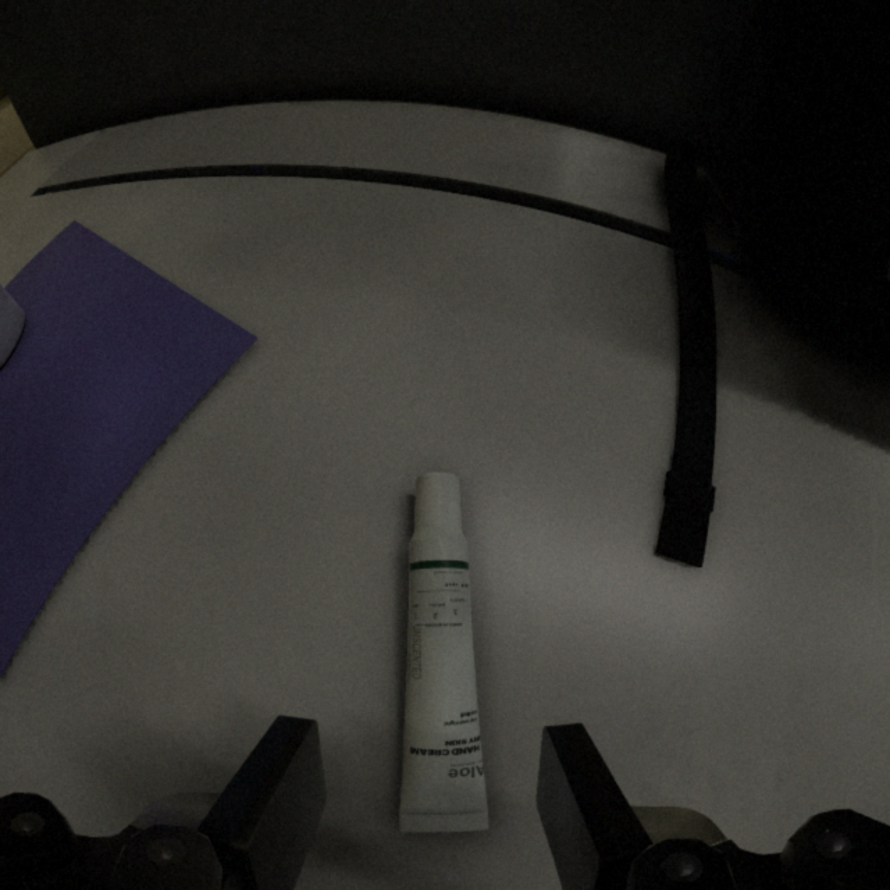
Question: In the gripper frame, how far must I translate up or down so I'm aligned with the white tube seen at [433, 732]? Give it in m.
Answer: For the arm to point straight at the white tube seen at [433, 732], its up/down shift in the gripper's own frame is 0.033 metres down.

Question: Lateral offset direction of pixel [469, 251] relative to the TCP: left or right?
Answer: Relative to the gripper, pixel [469, 251] is on the right.

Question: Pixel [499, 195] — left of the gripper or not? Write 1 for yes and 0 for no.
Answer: 0

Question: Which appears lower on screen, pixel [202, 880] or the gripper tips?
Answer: Pixel [202, 880] is lower in the picture.

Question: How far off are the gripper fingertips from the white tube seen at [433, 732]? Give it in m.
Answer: Measured from the fingertips, the white tube seen at [433, 732] is 0.073 metres away.

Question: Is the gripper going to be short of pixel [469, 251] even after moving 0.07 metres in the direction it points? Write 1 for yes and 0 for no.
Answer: 1

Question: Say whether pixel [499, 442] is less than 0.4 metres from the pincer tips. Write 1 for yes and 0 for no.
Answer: 1

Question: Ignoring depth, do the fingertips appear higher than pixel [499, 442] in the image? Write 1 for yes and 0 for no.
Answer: 0.

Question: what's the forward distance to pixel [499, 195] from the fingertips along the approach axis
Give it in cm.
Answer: Counting only the direction the gripper points, pixel [499, 195] is ahead of the jaw tips by 21.0 centimetres.

